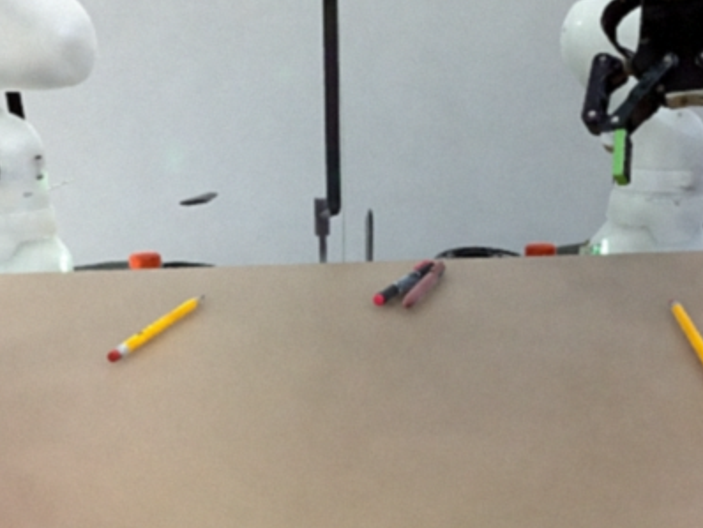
Okay, how far behind the surface at (x=451, y=502) does the surface at (x=385, y=295) sit in m? 0.318
Okay, how far behind the yellow pencil near (x=691, y=336) does the surface at (x=626, y=241) sit in m? 0.544
Okay, how far behind the surface at (x=398, y=410) does the surface at (x=696, y=66) sit in m? 0.187
At what distance from the camera does the black marker pen near (x=410, y=278) appear in m? 0.723
Work out how far the surface at (x=64, y=9) is from the camera's viewpoint. [m] 0.978
Quick one: depth of the surface at (x=34, y=295) in m? 0.732
Length of the straight line joining the yellow pencil near (x=691, y=336) and the black marker pen near (x=410, y=278) in m? 0.240
